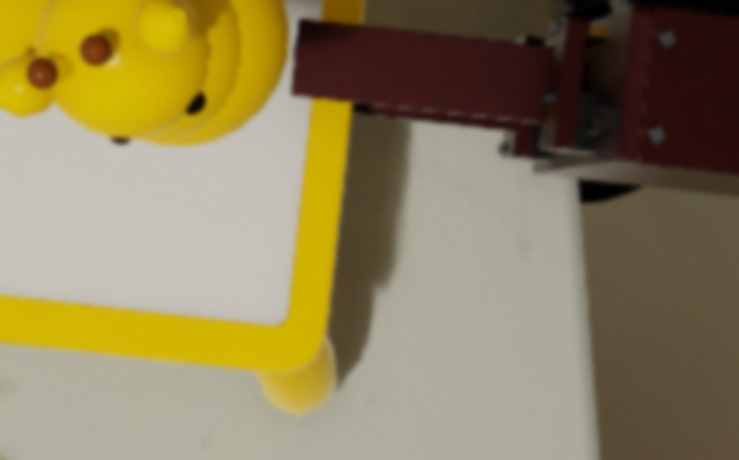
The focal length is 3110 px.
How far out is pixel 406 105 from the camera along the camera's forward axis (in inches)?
35.64

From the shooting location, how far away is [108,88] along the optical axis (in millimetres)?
741

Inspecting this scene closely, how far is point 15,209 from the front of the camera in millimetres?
925

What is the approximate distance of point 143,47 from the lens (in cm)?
73.5

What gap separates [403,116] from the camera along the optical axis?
968 millimetres

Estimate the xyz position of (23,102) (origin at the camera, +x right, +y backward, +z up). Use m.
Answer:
(-0.083, -0.749, 0.031)

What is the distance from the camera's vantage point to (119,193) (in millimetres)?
929

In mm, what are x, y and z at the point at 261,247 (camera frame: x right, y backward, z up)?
(-32, -935, -5)

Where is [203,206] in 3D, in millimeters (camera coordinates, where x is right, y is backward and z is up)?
(-50, -933, 7)

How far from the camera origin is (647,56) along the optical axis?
865mm

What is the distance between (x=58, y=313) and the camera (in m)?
0.924

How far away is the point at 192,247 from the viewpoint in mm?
932
